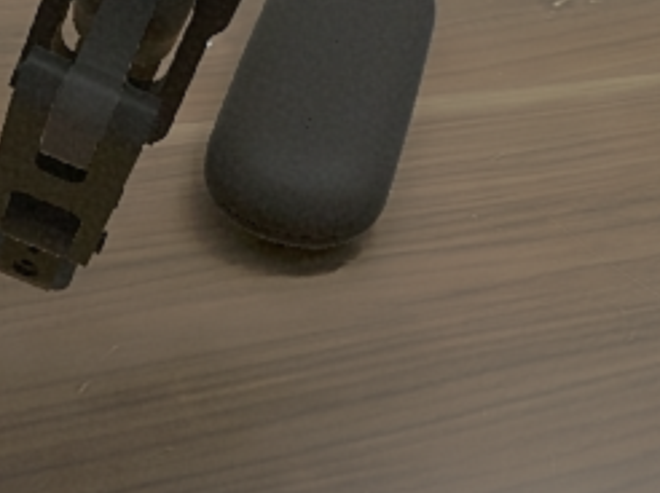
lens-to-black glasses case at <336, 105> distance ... 19.3 inches
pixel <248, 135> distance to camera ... 18.8 inches
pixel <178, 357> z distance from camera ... 17.7 inches
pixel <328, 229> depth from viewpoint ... 18.6 inches
